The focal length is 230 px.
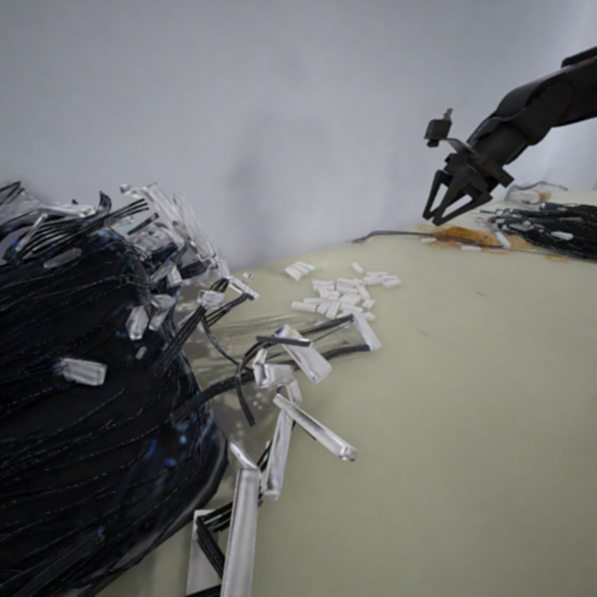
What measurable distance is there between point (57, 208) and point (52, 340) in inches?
2.84

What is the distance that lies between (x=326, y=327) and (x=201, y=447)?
0.347ft

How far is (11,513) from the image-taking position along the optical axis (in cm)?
8.3

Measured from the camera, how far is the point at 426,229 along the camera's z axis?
19.41 inches

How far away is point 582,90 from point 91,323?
0.57 metres

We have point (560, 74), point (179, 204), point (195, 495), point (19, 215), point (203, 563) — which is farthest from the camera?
point (560, 74)

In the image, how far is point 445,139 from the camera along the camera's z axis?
338 mm

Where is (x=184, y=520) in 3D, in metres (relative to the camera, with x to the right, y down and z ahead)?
(-0.050, 0.098, 0.101)

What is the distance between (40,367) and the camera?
0.356ft

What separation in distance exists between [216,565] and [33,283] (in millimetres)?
172

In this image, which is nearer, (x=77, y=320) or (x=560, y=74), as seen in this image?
(x=77, y=320)

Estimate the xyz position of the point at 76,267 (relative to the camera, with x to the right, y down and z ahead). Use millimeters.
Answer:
(-137, -19, 142)

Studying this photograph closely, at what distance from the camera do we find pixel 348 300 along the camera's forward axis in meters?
0.25

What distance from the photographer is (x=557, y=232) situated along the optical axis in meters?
0.41

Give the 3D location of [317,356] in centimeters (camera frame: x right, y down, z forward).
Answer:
(1.0, 3.0, 11.7)

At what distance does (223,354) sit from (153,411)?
4.4 centimetres

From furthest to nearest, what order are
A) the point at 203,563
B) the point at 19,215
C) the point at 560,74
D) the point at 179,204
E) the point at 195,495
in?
the point at 560,74
the point at 19,215
the point at 179,204
the point at 195,495
the point at 203,563

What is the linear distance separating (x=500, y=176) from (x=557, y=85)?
0.337 ft

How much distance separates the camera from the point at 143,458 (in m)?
0.11

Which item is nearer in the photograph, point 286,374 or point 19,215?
point 286,374

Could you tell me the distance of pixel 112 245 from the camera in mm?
153

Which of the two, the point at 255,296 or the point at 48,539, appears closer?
the point at 48,539

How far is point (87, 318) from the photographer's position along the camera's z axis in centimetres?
12.8
